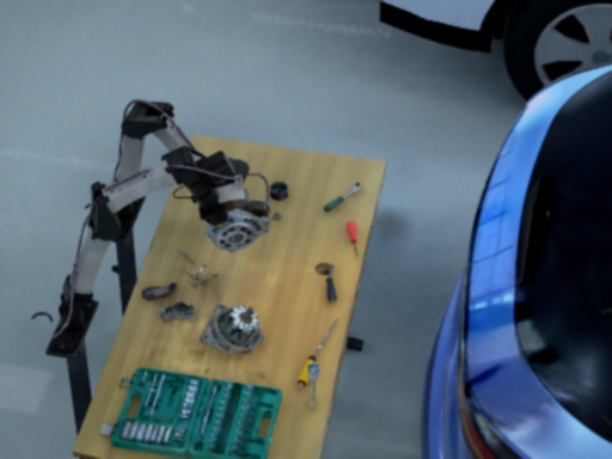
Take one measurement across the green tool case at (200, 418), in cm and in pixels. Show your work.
Actual span ≈ 39.1 cm
Edge pixels: (123, 406), (273, 430)
Span in pixels = sqrt((273 - 123)^2 + (430 - 406)^2) = 152 px
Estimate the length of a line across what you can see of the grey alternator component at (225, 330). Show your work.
Actual span ≈ 14.0 cm
Edge pixels: (209, 321), (255, 346)
Span in pixels = sqrt((255 - 209)^2 + (346 - 321)^2) = 52 px
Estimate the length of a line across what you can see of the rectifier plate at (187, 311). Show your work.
Actual span ≈ 9.4 cm
Edge pixels: (160, 313), (193, 310)
Span in pixels = sqrt((193 - 160)^2 + (313 - 310)^2) = 33 px
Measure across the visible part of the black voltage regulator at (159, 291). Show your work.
Actual span ≈ 9.8 cm
Edge pixels: (142, 296), (176, 287)
Span in pixels = sqrt((176 - 142)^2 + (296 - 287)^2) = 35 px
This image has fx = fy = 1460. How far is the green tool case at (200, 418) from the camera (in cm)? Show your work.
Distance from the camera = focal length * actual span / span in pixels = 1460 * 39.1 / 152 = 375.6 cm
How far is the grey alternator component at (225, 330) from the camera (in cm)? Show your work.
Distance from the camera = focal length * actual span / span in pixels = 1460 * 14.0 / 52 = 393.1 cm
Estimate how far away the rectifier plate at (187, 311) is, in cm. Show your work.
Distance from the camera = focal length * actual span / span in pixels = 1460 * 9.4 / 33 = 415.9 cm
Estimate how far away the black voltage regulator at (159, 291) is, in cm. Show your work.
Distance from the camera = focal length * actual span / span in pixels = 1460 * 9.8 / 35 = 408.8 cm
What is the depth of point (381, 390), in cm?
478.9
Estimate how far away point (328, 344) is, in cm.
392.4
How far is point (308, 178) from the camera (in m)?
4.433
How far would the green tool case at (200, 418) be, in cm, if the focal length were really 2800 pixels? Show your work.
Distance from the camera = focal length * actual span / span in pixels = 2800 * 39.1 / 152 = 720.3 cm
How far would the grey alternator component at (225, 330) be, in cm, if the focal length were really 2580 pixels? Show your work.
Distance from the camera = focal length * actual span / span in pixels = 2580 * 14.0 / 52 = 694.6 cm
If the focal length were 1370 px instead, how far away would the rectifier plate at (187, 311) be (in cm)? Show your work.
Distance from the camera = focal length * actual span / span in pixels = 1370 * 9.4 / 33 = 390.2 cm
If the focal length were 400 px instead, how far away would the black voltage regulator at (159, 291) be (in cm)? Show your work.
Distance from the camera = focal length * actual span / span in pixels = 400 * 9.8 / 35 = 112.0 cm
